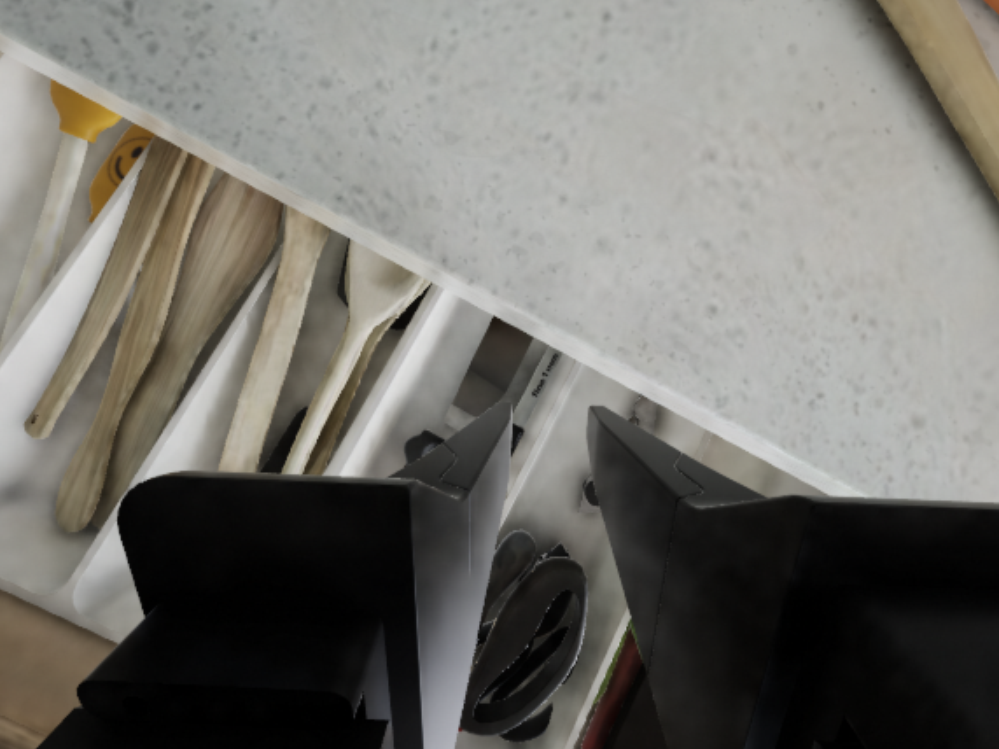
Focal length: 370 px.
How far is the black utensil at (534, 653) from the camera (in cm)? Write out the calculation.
Actual size: about 4.9 cm
Opposite edges: (490, 632), (570, 670)
Apparent size = sqrt((570 - 490)^2 + (670 - 632)^2) = 89 px
Depth = focal length * actual size / apparent size = 370 * 4.9 / 89 = 20.4 cm
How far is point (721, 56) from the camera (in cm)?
12.8
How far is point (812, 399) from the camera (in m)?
0.121
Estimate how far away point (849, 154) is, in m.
0.130
